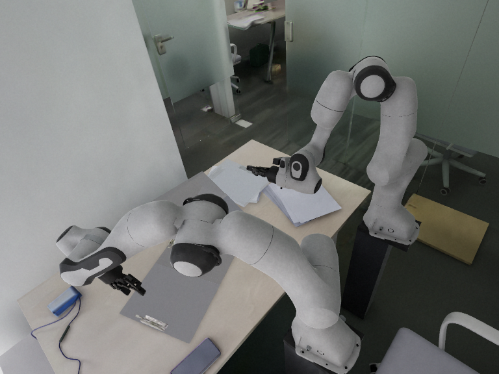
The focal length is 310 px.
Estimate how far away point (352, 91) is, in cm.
100.6
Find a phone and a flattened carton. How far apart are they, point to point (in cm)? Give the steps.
Phone: pixel (201, 356), depth ≈ 100.1 cm
Flattened carton: pixel (437, 236), depth ≈ 211.6 cm
Gap across the image ≈ 147.5 cm
Depth gap = 211.6 - 100.1 = 111.5 cm
Distance = √(gap across the image² + depth gap²) = √(147.5² + 111.5²) = 184.9 cm
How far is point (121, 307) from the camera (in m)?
1.172
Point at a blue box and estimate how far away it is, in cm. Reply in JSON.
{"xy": [67, 302], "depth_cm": 117.7}
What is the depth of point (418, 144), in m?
1.096
